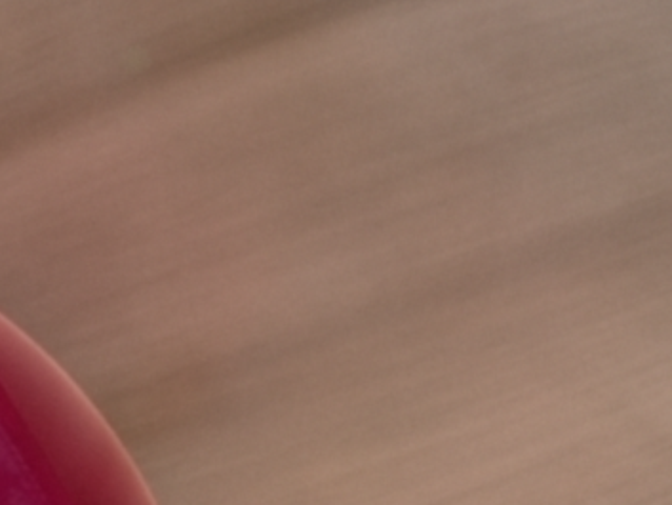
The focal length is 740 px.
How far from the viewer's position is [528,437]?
0.141 metres

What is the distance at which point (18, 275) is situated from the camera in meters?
0.123

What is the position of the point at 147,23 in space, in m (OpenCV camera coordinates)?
(-0.030, -0.039, 0.116)

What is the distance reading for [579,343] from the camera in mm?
138

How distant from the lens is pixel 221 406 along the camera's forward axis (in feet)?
0.437

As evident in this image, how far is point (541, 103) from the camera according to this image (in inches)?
4.98

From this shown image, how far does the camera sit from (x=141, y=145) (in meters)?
0.121

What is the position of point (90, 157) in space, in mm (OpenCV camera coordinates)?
(-41, -17, 120)

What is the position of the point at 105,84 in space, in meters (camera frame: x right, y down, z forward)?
(-0.038, -0.029, 0.118)

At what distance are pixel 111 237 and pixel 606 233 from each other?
90 mm

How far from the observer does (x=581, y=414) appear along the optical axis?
0.464 ft

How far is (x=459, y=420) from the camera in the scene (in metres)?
0.139

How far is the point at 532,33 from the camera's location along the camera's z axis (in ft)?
0.405
